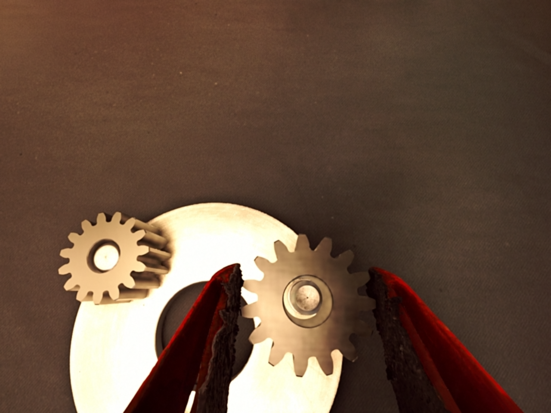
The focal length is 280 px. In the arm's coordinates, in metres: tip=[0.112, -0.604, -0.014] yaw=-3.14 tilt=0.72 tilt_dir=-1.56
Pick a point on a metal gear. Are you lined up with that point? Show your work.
Metal gear: at (136, 280)
Spot straight below the gripper: (302, 283)
Error right in the image ≈ -0.075 m
Error up in the image ≈ 0.001 m
Image right, in the arm's axes = (cos(yaw), sin(yaw)) = (cos(-3.14), sin(-3.14)) = (-1.000, -0.002)
Image up, in the arm's axes = (-sin(yaw), cos(yaw)) = (0.002, -1.000)
Move = error right · image right + error up · image up = -0.075 · (-1.000, -0.002) + 0.001 · (0.002, -1.000) = (0.075, -0.001) m
New position = tip + move = (0.112, -0.604) + (0.075, -0.001) = (0.187, -0.605) m
Distance to move = √(0.075² + (-0.001)²) = 0.075 m
Lined up (within 0.02 m)? 0.075 ≥ 0.02, so no
